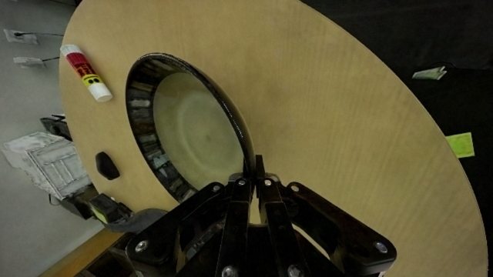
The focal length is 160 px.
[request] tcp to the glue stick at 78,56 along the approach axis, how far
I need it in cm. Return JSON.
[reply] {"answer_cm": 22.1}
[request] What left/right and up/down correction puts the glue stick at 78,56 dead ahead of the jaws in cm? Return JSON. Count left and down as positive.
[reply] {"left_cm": 34.5, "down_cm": -10.7}
